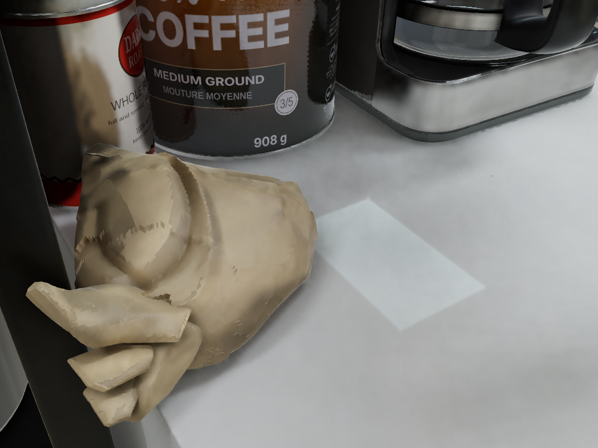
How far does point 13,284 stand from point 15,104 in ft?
0.240

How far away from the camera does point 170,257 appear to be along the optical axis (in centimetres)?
27.2

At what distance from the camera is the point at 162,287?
263 mm

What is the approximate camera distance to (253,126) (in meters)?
0.424

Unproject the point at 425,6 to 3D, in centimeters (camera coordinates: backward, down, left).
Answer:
(-44.6, -15.5, -9.0)

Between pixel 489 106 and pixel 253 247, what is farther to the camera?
pixel 489 106

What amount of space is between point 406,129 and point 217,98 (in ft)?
0.476

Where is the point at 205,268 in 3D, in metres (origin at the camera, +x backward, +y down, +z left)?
(-0.267, 0.019, 0.041)

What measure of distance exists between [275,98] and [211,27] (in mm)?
65

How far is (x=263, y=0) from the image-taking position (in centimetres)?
37.6

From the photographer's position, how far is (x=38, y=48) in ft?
1.055

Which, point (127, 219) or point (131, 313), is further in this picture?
point (127, 219)

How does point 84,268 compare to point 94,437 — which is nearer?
point 84,268

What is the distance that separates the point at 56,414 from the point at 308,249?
0.144m

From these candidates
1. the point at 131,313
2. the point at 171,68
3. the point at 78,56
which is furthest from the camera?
the point at 171,68

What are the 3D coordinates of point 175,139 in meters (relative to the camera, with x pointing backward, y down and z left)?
(-0.436, -0.061, 0.088)

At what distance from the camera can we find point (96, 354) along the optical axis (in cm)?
24.5

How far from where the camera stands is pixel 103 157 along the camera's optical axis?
12.80 inches

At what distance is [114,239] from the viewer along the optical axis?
10.82 inches

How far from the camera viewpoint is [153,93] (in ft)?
1.391

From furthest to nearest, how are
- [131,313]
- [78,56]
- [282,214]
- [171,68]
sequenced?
[171,68]
[78,56]
[282,214]
[131,313]

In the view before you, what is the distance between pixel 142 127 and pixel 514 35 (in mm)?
257

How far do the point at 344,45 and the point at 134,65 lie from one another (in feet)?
0.640
